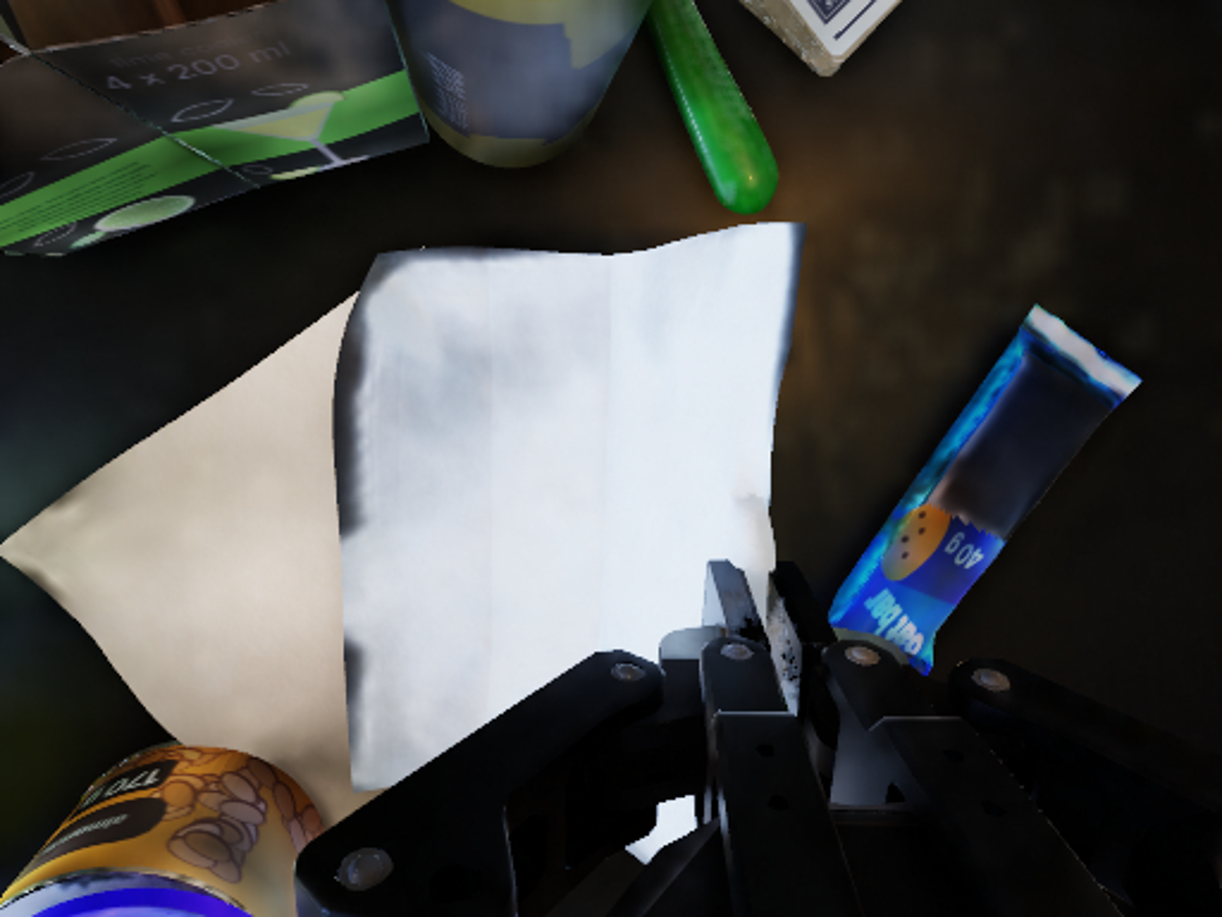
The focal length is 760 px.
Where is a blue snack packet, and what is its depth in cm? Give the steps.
Position in the image: (1015, 459)
Endpoints: (928, 461), (1018, 524)
Apparent size = √((1018 − 928)² + (524 − 461)²) = 110 px
Real size ≈ 4.0 cm
Distance from the camera = focal length × real size ÷ apparent size = 760 × 4.0 ÷ 110 = 27.6 cm
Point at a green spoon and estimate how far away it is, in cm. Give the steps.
Position in the image: (710, 91)
Endpoints: (682, 116), (739, 90)
Apparent size = √((739 − 682)² + (116 − 90)²) = 63 px
Real size ≈ 1.9 cm
Distance from the camera = focal length × real size ÷ apparent size = 760 × 1.9 ÷ 63 = 22.9 cm
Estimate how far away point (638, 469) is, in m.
0.221
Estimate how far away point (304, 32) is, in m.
0.134
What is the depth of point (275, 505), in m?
0.244
